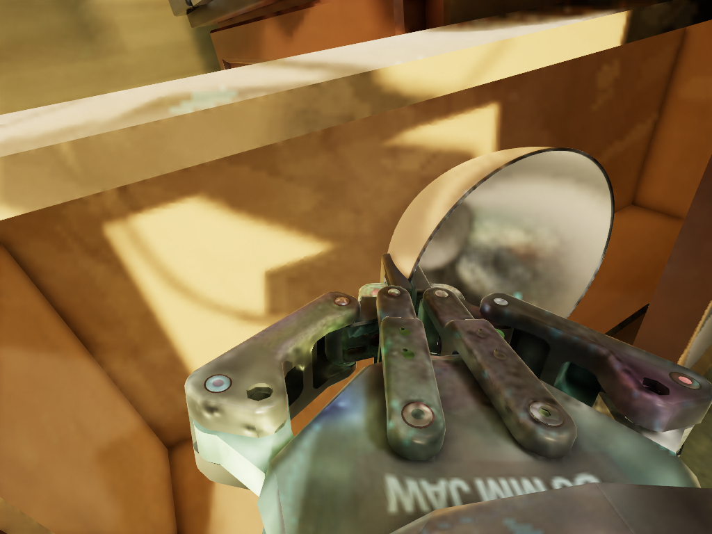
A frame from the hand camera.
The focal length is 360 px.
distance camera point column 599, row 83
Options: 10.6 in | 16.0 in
10.6 in

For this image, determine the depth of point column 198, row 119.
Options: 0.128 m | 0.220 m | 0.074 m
0.074 m

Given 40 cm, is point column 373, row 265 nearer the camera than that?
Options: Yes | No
Yes

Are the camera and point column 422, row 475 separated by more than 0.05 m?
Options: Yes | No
Yes

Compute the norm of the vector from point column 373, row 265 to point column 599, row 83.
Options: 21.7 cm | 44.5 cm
21.7 cm

